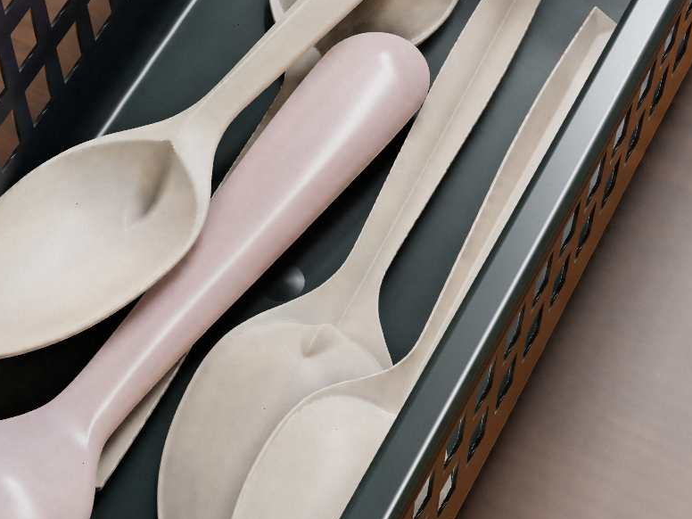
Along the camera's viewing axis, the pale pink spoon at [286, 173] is 53.6 cm out.
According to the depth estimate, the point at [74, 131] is 55.6 cm from the camera.
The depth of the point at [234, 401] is 50.7 cm.
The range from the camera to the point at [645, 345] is 53.4 cm.
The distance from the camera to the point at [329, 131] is 54.1 cm.
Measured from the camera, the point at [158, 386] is 51.8 cm away.
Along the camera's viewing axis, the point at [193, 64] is 57.1 cm out.
